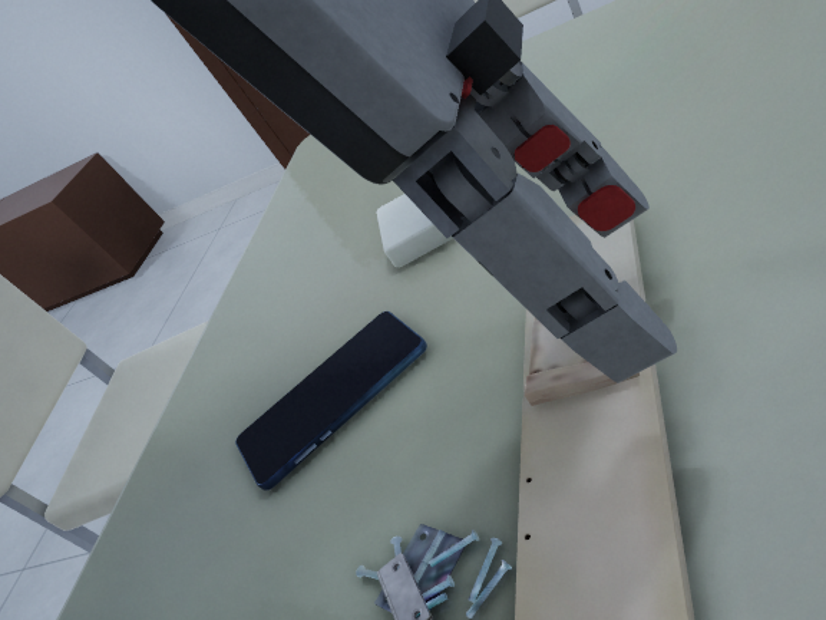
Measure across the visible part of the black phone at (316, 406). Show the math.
Physical size ≈ 15.9 cm
Edges: (248, 468), (407, 325)
Size in pixels = √((407 - 248)² + (468 - 325)²) = 214 px
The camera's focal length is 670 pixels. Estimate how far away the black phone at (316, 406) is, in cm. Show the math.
Distance = focal length · physical size / size in pixels = 670 · 15.9 / 214 = 49.8 cm
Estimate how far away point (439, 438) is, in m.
0.45
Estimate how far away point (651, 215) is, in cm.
52.0
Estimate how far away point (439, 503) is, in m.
0.41
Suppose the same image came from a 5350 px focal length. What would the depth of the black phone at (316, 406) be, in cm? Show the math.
Distance = focal length · physical size / size in pixels = 5350 · 15.9 / 214 = 397.5 cm
